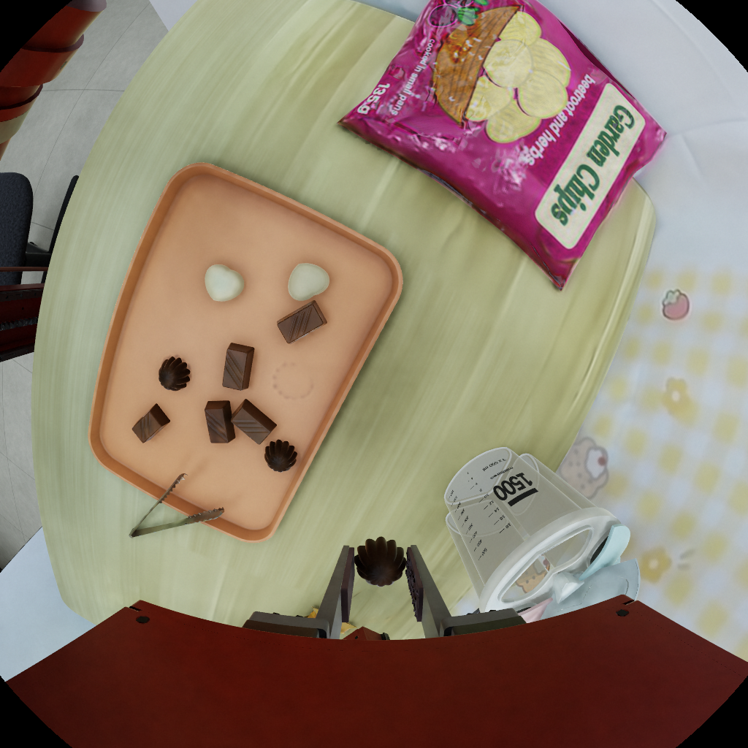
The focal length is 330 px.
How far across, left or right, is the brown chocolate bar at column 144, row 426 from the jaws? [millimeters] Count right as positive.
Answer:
-213
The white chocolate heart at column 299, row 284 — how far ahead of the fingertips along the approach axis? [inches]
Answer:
1.6
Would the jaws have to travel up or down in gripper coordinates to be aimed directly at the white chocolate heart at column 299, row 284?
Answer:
up
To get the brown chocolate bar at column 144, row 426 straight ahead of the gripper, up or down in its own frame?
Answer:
up
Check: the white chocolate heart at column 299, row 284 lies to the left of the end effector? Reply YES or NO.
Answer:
YES.
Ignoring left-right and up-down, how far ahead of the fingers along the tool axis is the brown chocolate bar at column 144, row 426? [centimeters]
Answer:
6.6
